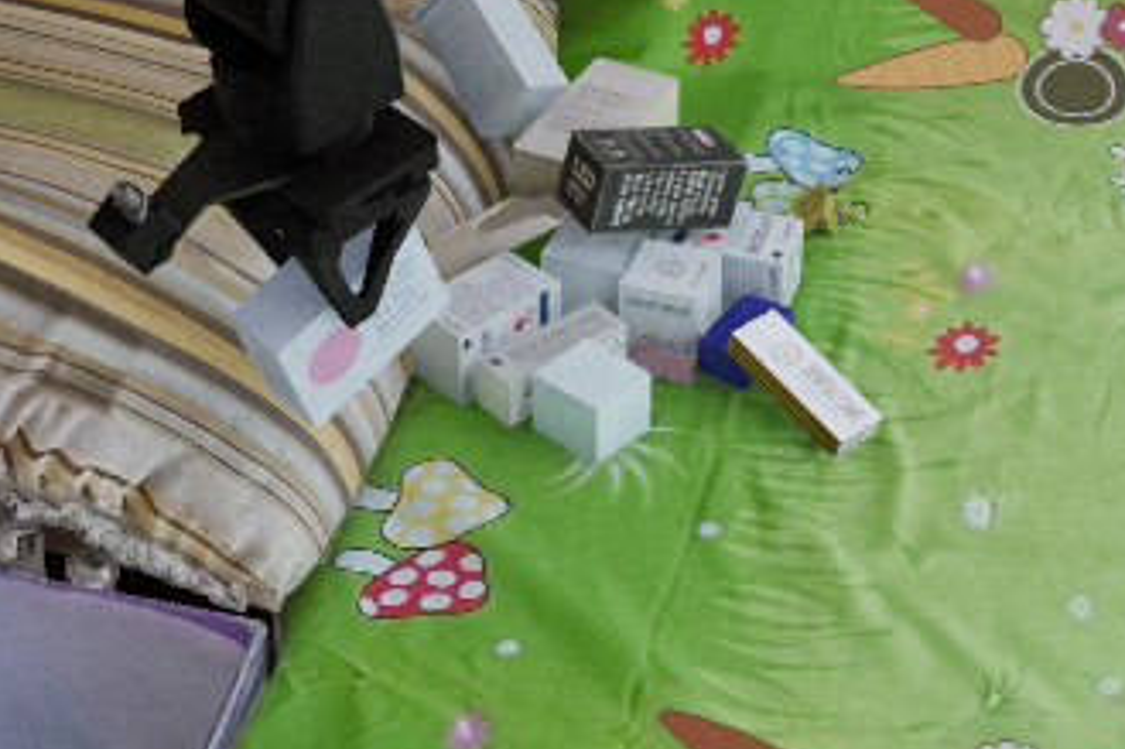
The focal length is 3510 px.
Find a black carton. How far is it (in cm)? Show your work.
Position in the image: (630, 200)
Edge pixels: (557, 184), (745, 174)
Size in pixels = √((745 - 557)² + (184 - 174)²) = 188 px
Physical size ≈ 9.4 cm
Distance = focal length × physical size / size in pixels = 3510 × 9.4 / 188 = 175.5 cm
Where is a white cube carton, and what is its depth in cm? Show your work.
Position in the image: (606, 398)
Edge pixels: (537, 372), (646, 430)
Size in pixels = √((646 - 537)² + (430 - 372)²) = 123 px
Physical size ≈ 6.1 cm
Distance = focal length × physical size / size in pixels = 3510 × 6.1 / 123 = 174.1 cm
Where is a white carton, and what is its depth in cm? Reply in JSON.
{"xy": [760, 241], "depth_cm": 174.2}
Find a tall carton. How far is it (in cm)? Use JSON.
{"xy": [453, 15], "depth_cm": 181.9}
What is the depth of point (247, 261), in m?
1.66
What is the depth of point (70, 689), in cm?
161.0
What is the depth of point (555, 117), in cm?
180.5
